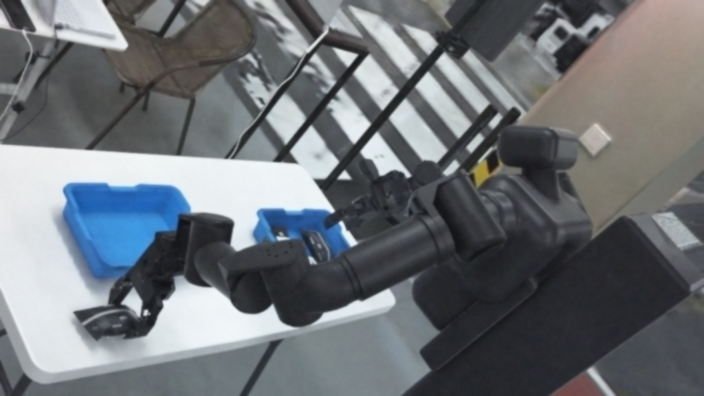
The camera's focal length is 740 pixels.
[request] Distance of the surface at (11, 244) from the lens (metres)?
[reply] 1.50 meters
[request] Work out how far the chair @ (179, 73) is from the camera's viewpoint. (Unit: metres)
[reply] 3.20 meters
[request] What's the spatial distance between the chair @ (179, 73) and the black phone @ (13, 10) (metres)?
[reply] 1.06 meters
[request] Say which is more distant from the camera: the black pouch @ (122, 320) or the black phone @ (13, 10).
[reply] the black phone
